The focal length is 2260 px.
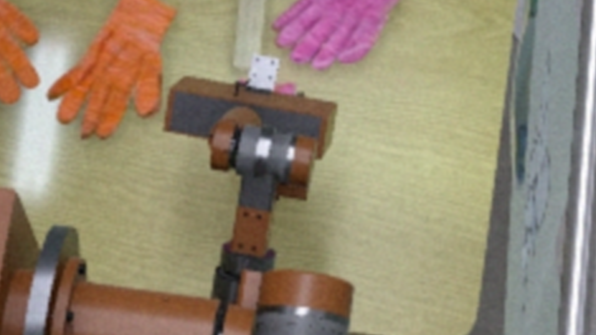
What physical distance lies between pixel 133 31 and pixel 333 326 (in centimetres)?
84.1

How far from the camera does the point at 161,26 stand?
8.301 ft

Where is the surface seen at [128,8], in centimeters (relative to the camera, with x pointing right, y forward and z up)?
(-19.1, 253.6, 17.8)

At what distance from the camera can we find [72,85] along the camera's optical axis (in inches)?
98.94

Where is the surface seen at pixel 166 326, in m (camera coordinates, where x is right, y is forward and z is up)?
(-0.102, 1.750, -0.123)

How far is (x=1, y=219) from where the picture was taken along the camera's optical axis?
1.720 metres

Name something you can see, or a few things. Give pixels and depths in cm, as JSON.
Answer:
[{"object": "pink glove", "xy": [361, 6], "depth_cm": 253.6}]

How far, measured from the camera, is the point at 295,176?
80.42 inches

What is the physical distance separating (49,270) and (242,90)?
1.849ft

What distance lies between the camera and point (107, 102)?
2.505 metres

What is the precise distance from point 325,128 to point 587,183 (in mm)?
805

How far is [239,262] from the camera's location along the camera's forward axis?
81.28 inches

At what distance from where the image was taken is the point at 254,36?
2528 mm

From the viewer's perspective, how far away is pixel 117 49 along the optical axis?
252.0 centimetres
